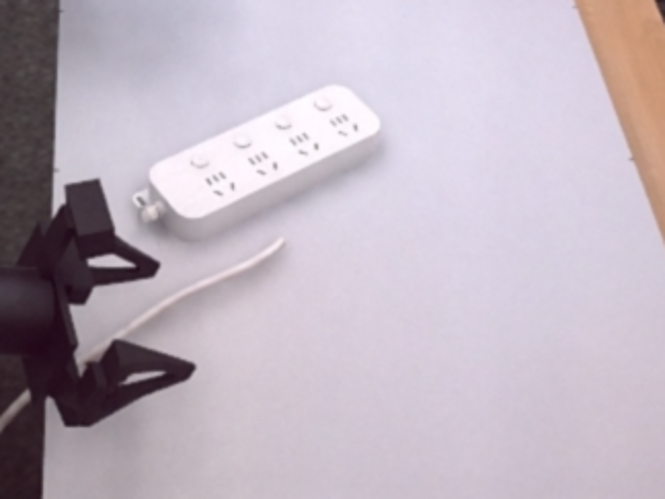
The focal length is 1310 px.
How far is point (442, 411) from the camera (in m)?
0.96
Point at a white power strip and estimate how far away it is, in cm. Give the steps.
Position in the image: (280, 138)
Opposite edges: (238, 125), (276, 202)
Span in pixels = √((276 - 238)² + (202 - 125)²) = 86 px
Physical span ≈ 7.4 cm
Depth = focal length · physical span / span in pixels = 1310 · 7.4 / 86 = 112.7 cm
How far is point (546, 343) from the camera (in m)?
1.01
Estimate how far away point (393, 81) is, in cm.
120.1
